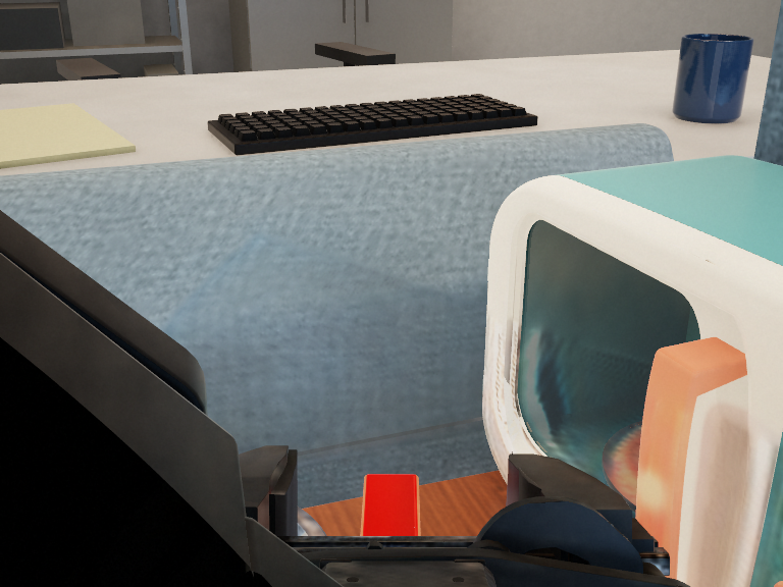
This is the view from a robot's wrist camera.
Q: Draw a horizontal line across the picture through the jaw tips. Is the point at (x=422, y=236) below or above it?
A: above
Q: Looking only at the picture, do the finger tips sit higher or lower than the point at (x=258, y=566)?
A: higher
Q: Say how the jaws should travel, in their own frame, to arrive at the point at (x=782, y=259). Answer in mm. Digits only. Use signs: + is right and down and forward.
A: 103, -59, 26
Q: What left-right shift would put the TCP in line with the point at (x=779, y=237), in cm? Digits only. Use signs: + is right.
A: 11.0
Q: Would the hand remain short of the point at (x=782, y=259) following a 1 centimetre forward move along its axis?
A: yep
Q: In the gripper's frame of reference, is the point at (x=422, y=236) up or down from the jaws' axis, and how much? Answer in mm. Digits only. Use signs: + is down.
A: -69
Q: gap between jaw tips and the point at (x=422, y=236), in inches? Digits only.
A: 10.8
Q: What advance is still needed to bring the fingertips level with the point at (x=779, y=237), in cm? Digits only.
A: 4.2
